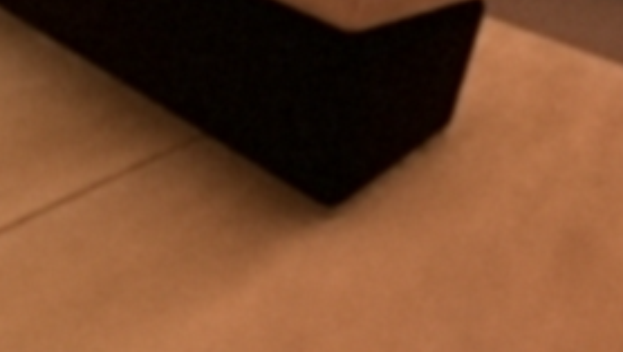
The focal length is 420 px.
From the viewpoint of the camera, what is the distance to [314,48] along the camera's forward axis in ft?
0.206

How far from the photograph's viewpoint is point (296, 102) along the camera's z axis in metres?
0.070

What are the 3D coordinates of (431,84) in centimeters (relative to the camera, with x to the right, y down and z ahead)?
(2.7, -1.8, 8.3)

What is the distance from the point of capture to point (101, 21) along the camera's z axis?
0.334ft

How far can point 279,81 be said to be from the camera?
71 mm

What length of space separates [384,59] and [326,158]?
18 mm

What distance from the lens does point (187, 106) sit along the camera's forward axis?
9.4 cm

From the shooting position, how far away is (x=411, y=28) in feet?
0.226

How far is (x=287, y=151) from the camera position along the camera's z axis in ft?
0.254

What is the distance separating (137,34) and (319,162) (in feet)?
0.152

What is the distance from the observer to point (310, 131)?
71mm

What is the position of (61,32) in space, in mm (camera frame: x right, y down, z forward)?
(-52, -31, 117)

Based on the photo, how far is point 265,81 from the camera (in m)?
0.074

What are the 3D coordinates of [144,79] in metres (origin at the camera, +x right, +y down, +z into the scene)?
(-0.031, -0.018, 0.101)

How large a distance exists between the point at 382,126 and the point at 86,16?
69 millimetres

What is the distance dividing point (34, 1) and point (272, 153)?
0.074 meters
